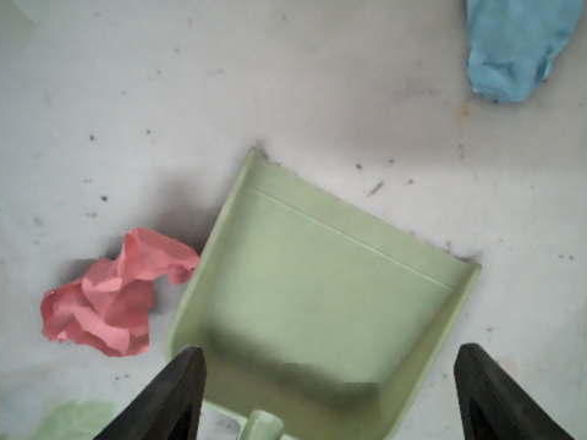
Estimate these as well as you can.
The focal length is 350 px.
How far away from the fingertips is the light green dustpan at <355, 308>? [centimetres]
It measures 8.6 centimetres.

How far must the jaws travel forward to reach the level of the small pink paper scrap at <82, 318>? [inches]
2.0 inches along the approach axis.

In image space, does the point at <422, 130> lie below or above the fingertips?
In the picture, the point at <422, 130> is above the fingertips.

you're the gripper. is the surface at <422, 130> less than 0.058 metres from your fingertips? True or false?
false

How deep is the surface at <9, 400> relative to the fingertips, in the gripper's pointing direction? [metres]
Estimated 0.044 metres.

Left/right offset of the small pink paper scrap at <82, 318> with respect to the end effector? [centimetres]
Maybe 11.3 centimetres left.

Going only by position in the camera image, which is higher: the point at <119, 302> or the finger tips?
In the camera image, the point at <119, 302> appears higher than the finger tips.

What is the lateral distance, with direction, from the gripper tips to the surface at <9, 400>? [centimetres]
Close to 16.7 centimetres left.

